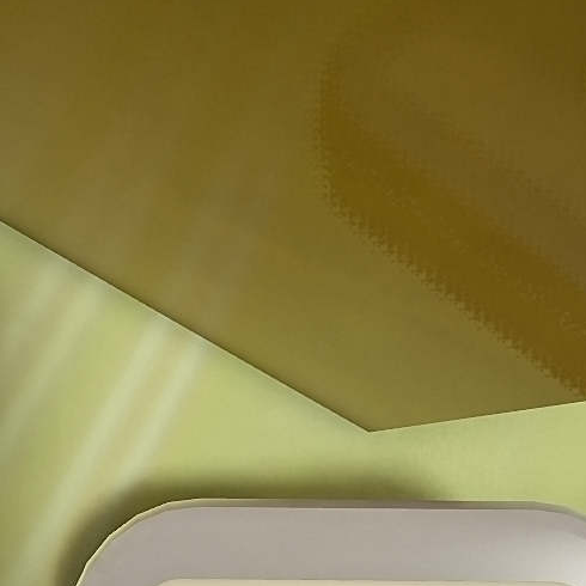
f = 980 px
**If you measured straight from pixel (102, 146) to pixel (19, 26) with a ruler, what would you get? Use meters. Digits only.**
0.017

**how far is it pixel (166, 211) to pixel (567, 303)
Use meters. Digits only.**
0.044

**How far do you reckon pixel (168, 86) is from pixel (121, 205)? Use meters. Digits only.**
0.029

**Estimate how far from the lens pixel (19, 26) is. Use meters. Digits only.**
0.087

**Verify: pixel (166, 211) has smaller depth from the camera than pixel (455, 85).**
no

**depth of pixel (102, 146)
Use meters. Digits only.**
0.101

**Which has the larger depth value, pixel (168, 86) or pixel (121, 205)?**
pixel (121, 205)

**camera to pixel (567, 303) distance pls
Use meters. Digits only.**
0.092

